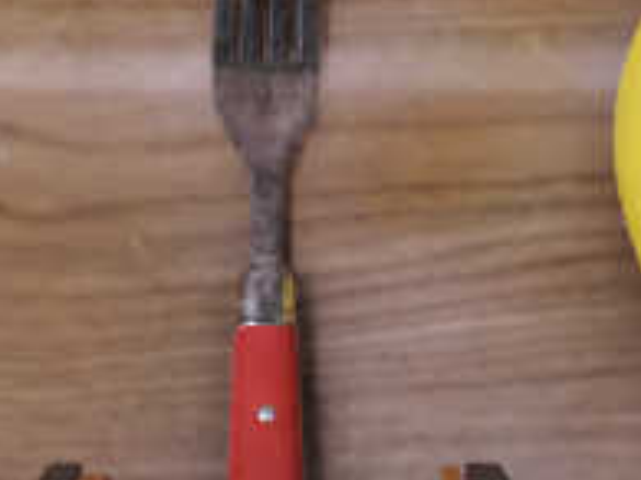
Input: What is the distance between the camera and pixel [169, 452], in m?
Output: approx. 0.199 metres
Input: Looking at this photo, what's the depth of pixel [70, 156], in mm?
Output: approx. 228 millimetres
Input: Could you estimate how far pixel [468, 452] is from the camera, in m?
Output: approx. 0.202 metres
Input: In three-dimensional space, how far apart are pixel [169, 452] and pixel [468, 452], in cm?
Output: approx. 6.1 centimetres
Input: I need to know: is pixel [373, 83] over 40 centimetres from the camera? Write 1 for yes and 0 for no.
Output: 0
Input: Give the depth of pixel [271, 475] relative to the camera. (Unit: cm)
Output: approx. 18.4 centimetres
